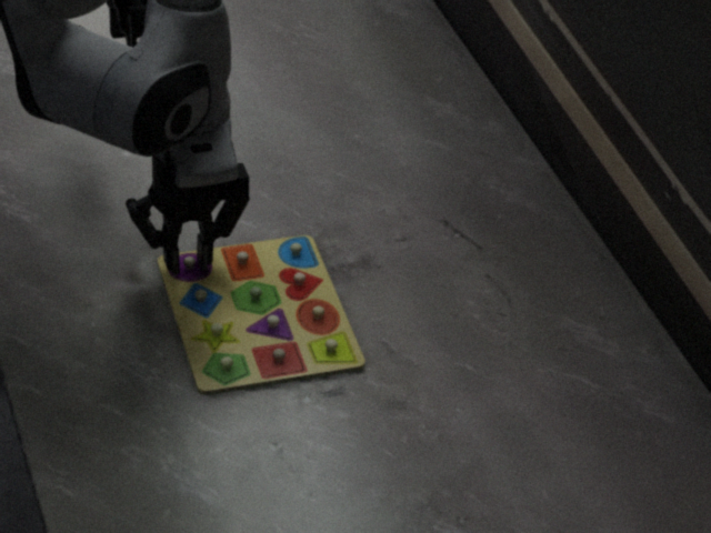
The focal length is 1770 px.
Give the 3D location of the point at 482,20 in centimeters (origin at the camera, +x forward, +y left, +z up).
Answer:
(231.0, -16.6, 32.1)

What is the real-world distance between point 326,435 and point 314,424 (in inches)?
0.75

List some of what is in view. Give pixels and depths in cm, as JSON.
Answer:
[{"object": "puzzle board", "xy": [266, 261], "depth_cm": 197.3}]

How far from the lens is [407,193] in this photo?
209.3 centimetres

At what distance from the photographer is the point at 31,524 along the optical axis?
263.1 cm

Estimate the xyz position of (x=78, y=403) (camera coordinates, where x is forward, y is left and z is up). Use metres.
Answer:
(1.794, 0.281, -0.139)

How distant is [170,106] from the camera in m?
1.68

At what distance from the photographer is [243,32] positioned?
2345mm

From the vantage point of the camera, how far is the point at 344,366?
1.85 metres

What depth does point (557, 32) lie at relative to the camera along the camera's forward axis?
2.09 metres

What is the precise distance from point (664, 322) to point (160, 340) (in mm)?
556

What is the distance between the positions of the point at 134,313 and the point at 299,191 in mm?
286

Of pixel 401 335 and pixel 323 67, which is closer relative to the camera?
pixel 401 335

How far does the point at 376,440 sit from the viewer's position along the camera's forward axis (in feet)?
5.83

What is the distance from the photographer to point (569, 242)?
80.24 inches

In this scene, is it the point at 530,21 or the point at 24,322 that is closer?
the point at 24,322

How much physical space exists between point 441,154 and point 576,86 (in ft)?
0.63

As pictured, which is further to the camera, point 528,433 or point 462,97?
point 462,97
